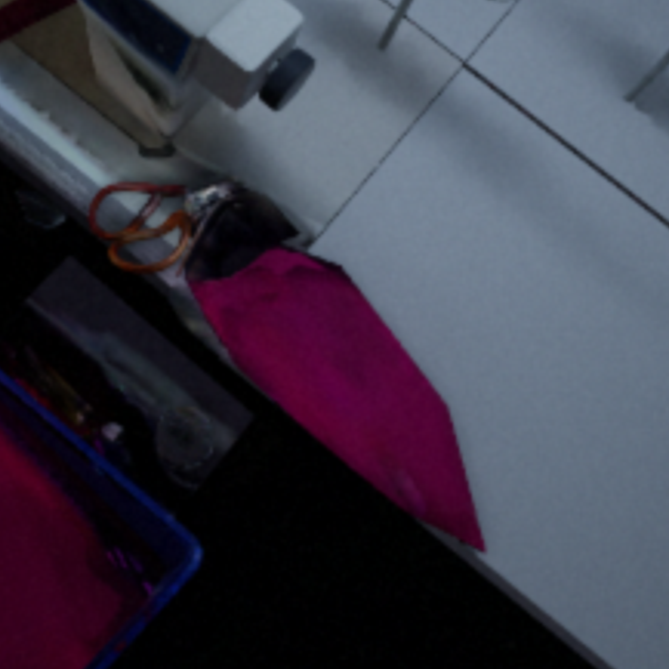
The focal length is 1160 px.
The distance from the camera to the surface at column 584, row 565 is 1.40 m.
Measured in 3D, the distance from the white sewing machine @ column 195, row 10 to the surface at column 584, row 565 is 0.78 m.
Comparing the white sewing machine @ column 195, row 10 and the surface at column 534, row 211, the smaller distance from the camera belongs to the white sewing machine @ column 195, row 10.
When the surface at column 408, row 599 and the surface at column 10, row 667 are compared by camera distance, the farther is the surface at column 408, row 599.
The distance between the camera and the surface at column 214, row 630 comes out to 2.02 m.
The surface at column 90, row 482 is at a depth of 1.51 m.
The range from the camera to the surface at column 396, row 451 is 1.35 m.
